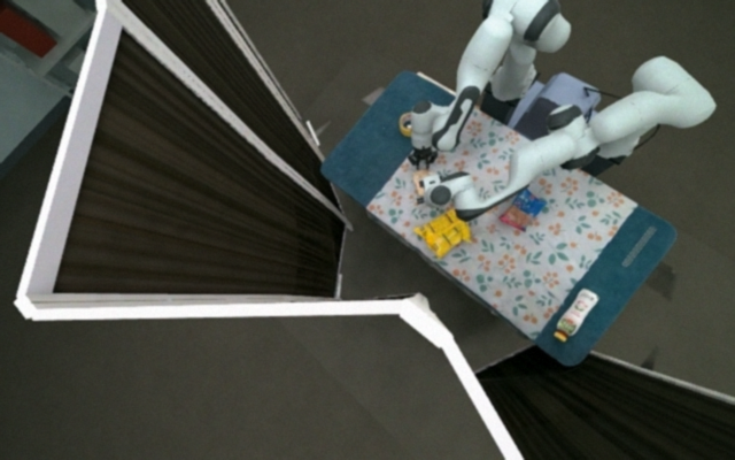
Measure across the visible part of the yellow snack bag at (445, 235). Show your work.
True size: about 14.1 cm
Endpoints: (436, 218), (451, 247)
Apparent size = sqrt((451 - 436)^2 + (247 - 218)^2) = 33 px
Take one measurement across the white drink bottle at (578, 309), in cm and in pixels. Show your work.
True size: about 19.6 cm
Endpoints: (561, 334), (591, 292)
Apparent size = sqrt((591 - 561)^2 + (334 - 292)^2) = 52 px
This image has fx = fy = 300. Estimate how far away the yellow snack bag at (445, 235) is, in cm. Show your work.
Depth = focal length * true size / apparent size = 300 * 14.1 / 33 = 128.2 cm
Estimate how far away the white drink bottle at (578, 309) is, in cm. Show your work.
Depth = focal length * true size / apparent size = 300 * 19.6 / 52 = 113.1 cm
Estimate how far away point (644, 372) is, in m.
0.90
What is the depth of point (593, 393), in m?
0.94
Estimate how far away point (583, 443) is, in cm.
76.6
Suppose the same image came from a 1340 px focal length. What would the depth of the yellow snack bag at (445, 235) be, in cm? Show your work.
Depth = focal length * true size / apparent size = 1340 * 14.1 / 33 = 572.5 cm
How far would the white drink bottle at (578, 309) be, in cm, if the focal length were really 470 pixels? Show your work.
Depth = focal length * true size / apparent size = 470 * 19.6 / 52 = 177.2 cm
